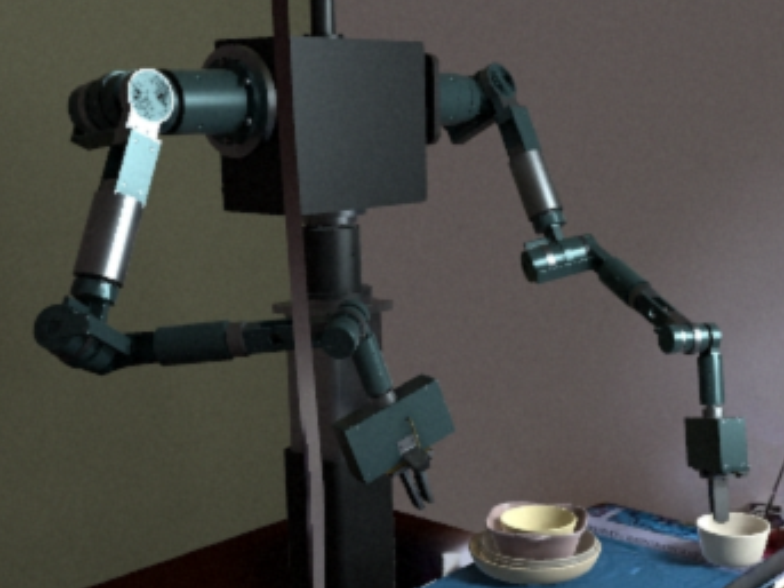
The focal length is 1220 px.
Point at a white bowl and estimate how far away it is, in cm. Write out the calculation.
Pixel: (741, 550)
Edges: (700, 539), (768, 539)
Apparent size = 768 - 700 = 68 px
Physical size ~ 10.2 cm
Depth = focal length * physical size / apparent size = 1220 * 10.2 / 68 = 183.0 cm
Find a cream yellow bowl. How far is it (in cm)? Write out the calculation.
Pixel: (556, 525)
Edges: (500, 520), (576, 520)
Apparent size = 576 - 500 = 76 px
Physical size ~ 11.7 cm
Depth = focal length * physical size / apparent size = 1220 * 11.7 / 76 = 187.8 cm
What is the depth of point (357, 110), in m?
1.94
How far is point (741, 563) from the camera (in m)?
1.88
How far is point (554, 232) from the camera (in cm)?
218.1
